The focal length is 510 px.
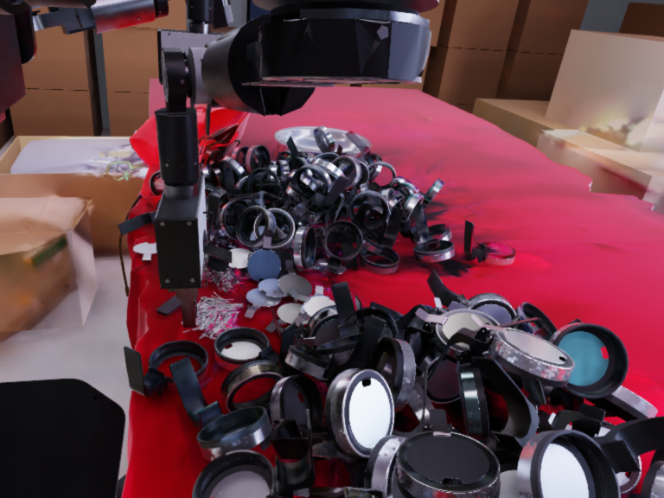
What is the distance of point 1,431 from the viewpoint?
99.4 cm

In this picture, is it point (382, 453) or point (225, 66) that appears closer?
point (225, 66)

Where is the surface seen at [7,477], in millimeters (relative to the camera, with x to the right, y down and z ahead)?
(-601, 423, 908)

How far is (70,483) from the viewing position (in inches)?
36.06

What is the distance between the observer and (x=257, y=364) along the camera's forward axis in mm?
560

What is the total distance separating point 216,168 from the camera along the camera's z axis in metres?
1.13

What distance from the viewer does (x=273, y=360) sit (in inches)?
25.03

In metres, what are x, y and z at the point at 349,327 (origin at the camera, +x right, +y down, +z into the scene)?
(0.021, 0.095, 0.627)

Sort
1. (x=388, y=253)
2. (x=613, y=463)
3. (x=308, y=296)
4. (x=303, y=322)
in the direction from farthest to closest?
(x=388, y=253)
(x=308, y=296)
(x=303, y=322)
(x=613, y=463)

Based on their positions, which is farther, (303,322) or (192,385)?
(303,322)

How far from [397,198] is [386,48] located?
0.83m

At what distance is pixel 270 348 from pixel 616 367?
0.38 meters

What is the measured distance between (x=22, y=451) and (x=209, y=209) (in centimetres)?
61.1

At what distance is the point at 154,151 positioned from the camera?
3.683 feet

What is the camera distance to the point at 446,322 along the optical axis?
0.59 meters

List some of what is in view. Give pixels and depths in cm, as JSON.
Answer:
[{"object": "loose lid disc", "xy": [261, 261], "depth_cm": 84.3}, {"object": "dark tabbed ring", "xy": [191, 396], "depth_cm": 55.0}, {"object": "handle ring", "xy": [139, 385], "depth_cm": 55.6}]

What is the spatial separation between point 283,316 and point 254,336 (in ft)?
0.24

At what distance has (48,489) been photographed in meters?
0.90
